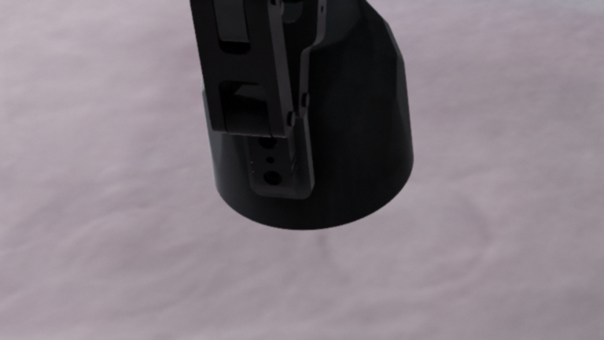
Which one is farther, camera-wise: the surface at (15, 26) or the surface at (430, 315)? the surface at (15, 26)
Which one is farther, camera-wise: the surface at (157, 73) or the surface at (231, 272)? the surface at (157, 73)
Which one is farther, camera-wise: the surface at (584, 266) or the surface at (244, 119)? the surface at (584, 266)
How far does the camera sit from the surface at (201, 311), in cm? 68.0 cm
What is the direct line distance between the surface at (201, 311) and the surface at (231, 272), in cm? 2.5 cm
